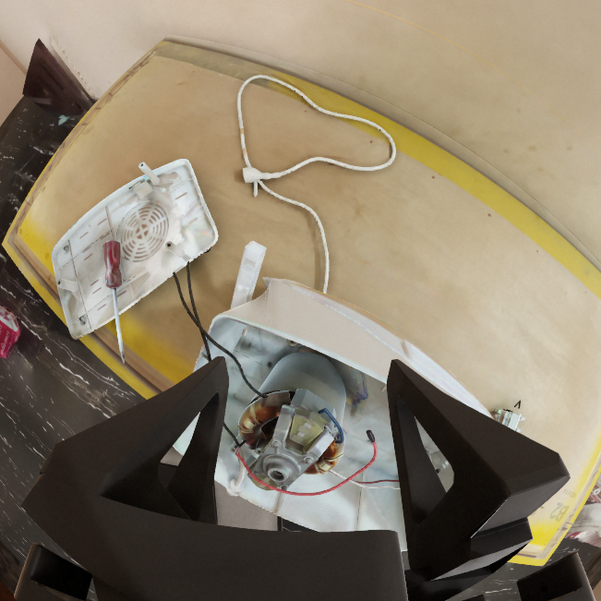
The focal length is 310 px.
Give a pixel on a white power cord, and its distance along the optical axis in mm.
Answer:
(249, 174), 324 mm

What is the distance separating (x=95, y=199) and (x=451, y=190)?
481 mm

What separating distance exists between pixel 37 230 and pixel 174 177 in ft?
0.883

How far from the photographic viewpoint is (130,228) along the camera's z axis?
1.052 feet

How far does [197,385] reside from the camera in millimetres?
87

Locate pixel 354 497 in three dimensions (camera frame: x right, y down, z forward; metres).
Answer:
(0.049, 0.189, 0.248)

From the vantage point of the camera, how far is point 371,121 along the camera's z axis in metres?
0.350

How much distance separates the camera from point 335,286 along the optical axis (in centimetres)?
32.2

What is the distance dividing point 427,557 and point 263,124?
1.418 ft

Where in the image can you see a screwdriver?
(113, 274)

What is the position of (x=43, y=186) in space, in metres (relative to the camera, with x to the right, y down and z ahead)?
(-0.431, -0.186, 0.359)

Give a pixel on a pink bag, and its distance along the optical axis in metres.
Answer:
(1, 324), 0.772 metres

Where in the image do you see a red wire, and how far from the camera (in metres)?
(370, 462), 0.166 metres

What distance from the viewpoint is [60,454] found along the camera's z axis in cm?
4.3

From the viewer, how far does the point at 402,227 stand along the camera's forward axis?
32.9 cm

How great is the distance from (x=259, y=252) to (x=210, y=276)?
12.7 centimetres

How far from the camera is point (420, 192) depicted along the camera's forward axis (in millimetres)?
335

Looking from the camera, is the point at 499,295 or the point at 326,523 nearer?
the point at 326,523

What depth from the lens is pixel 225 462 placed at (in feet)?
0.767

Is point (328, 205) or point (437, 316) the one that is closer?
point (437, 316)

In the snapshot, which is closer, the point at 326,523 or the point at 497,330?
the point at 326,523
